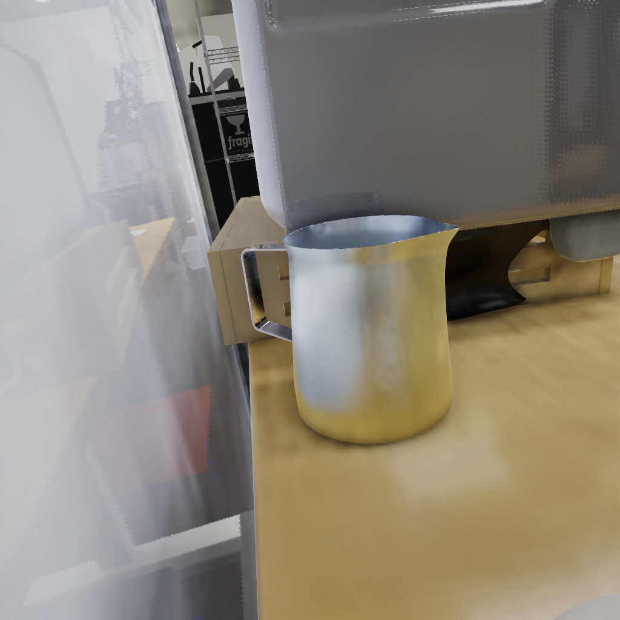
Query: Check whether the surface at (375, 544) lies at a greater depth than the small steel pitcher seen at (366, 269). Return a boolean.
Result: False
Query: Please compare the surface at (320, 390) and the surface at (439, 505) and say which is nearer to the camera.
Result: The surface at (439, 505)
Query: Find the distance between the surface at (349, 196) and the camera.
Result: 10.1 in
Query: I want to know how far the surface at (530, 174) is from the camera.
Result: 10.3 in
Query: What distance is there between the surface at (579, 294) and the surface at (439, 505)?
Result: 9.0 in
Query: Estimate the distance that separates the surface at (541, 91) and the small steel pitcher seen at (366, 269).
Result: 5.9 in
